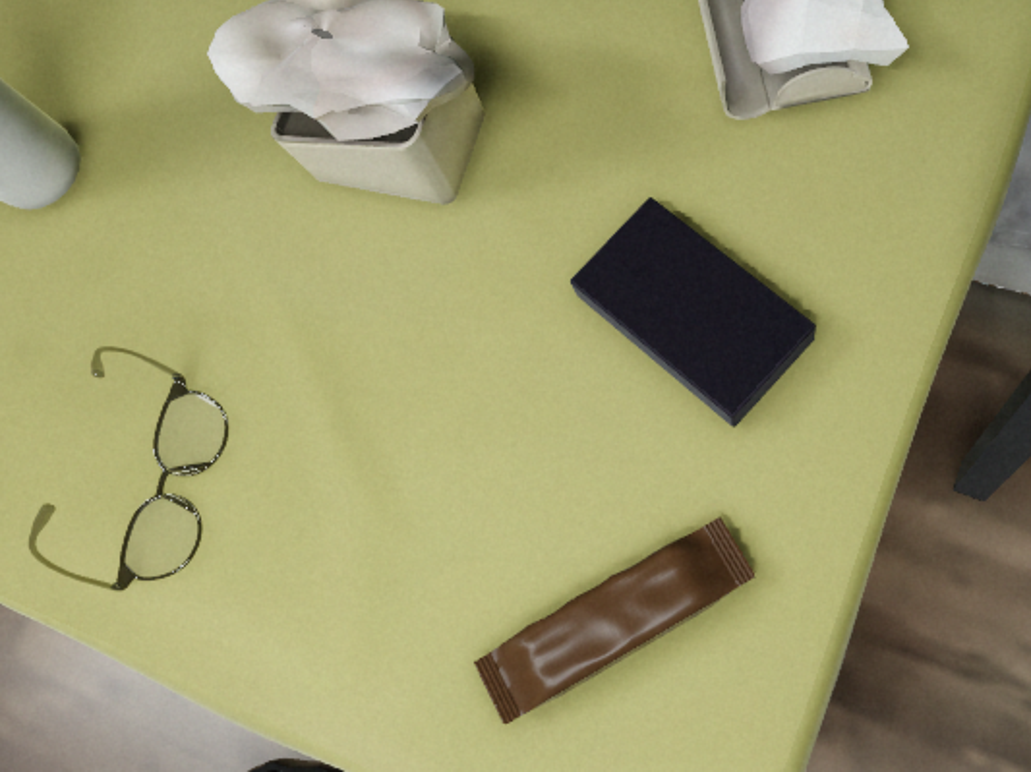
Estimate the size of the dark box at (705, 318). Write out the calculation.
Actual size ~ 14.2 cm
Edge pixels: (610, 238), (777, 379)
Size in the image = sqrt((777 - 610)**2 + (379 - 238)**2) = 219 px
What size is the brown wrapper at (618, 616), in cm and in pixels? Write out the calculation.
Actual size ~ 17.1 cm
Edge pixels: (487, 694), (738, 546)
Size in the image = sqrt((738 - 487)**2 + (694 - 546)**2) = 291 px
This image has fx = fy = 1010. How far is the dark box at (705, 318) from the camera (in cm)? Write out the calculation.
Distance = focal length * actual size / size in the image = 1010 * 14.2 / 219 = 65.5 cm
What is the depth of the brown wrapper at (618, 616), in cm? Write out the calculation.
Distance = focal length * actual size / size in the image = 1010 * 17.1 / 291 = 59.4 cm
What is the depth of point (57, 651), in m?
1.476
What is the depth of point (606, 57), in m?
0.726
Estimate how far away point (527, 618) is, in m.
0.617
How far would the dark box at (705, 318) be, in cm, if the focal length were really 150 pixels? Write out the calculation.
Distance = focal length * actual size / size in the image = 150 * 14.2 / 219 = 9.7 cm
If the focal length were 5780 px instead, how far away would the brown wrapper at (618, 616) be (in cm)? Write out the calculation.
Distance = focal length * actual size / size in the image = 5780 * 17.1 / 291 = 339.6 cm
